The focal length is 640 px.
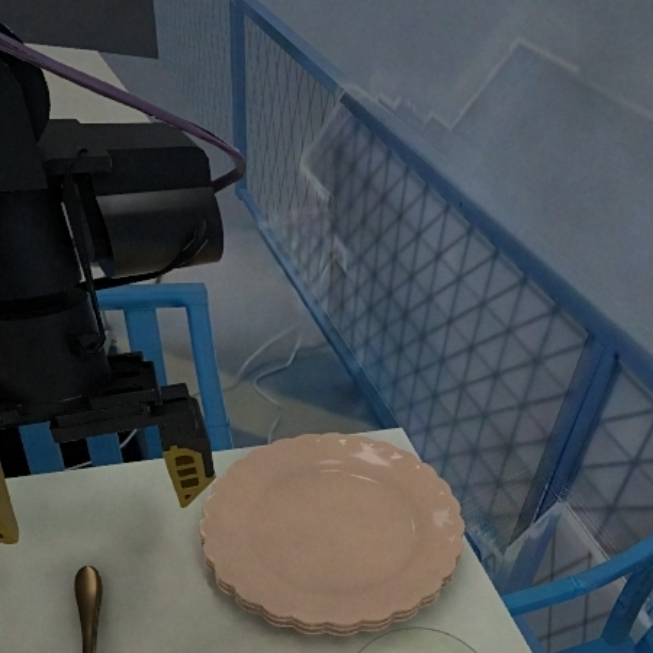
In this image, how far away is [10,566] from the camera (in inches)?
21.16

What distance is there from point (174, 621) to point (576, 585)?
47.4 cm

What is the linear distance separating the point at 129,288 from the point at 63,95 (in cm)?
87.5

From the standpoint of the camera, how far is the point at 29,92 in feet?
1.073

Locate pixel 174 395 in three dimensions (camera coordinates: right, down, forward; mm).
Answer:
(-86, 48, 422)

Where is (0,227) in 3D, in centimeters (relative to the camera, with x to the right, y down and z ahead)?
(-13.9, -3.6, 35.2)

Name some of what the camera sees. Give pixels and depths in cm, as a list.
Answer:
- pink plate (341, 507): 58.4 cm

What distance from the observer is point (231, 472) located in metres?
0.597

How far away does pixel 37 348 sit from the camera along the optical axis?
371mm

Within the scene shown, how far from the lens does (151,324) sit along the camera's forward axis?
823mm

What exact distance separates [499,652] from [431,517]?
0.455 ft

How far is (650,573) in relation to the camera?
0.724 metres

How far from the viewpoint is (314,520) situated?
56.9cm

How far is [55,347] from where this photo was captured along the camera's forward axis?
1.228ft
